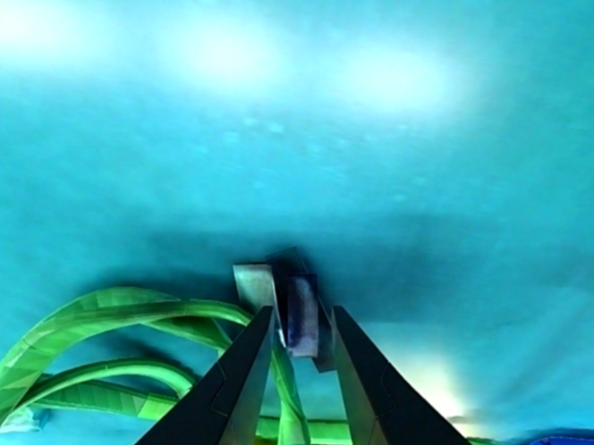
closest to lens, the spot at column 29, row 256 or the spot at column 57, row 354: The spot at column 57, row 354
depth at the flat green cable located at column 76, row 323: 0.11 meters
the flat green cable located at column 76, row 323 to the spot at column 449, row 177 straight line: 0.15 meters
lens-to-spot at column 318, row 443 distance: 0.20 meters
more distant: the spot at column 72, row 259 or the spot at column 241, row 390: The spot at column 72, row 259
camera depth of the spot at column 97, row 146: 0.11 meters
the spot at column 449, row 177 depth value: 0.11 meters
